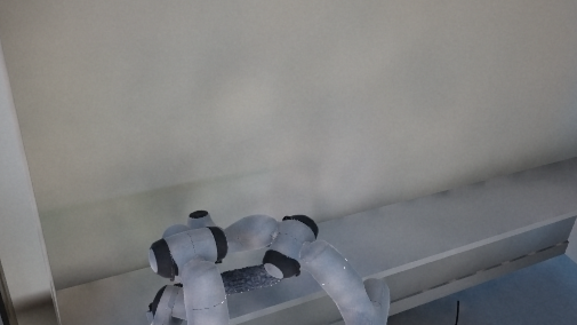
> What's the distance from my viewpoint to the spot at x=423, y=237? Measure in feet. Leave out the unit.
8.8
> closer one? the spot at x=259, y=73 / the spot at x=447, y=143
spot at x=259, y=73
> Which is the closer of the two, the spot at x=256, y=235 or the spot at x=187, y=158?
spot at x=256, y=235
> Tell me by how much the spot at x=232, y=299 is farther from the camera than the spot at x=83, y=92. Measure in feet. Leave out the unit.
1.3
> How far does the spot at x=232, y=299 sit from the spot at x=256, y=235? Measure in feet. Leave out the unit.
2.2
